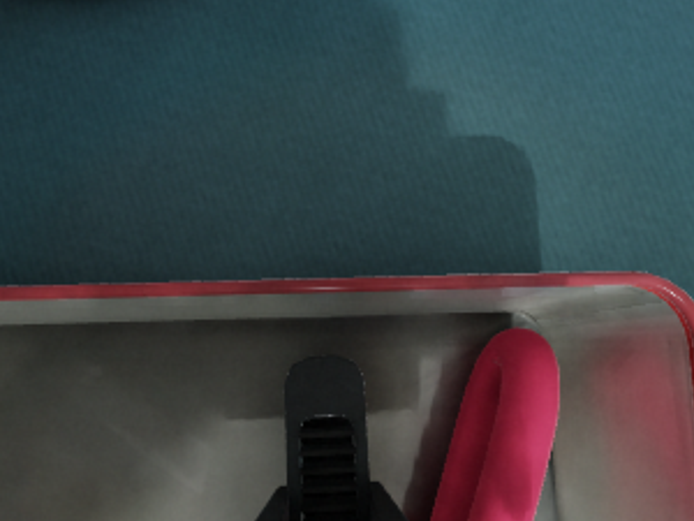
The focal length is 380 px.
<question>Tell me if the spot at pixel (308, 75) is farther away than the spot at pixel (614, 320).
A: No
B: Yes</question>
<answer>B</answer>
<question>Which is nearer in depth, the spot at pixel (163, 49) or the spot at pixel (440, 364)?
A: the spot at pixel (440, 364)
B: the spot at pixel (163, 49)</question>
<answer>A</answer>
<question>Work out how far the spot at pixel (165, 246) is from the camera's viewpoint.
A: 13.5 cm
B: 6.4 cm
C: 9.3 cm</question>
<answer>A</answer>
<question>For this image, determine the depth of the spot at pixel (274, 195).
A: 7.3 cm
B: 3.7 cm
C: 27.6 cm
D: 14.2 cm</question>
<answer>D</answer>
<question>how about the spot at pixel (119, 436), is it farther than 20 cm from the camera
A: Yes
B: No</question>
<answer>B</answer>
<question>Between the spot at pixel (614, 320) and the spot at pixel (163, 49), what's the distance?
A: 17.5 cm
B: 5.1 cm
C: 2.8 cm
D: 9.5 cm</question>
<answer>A</answer>
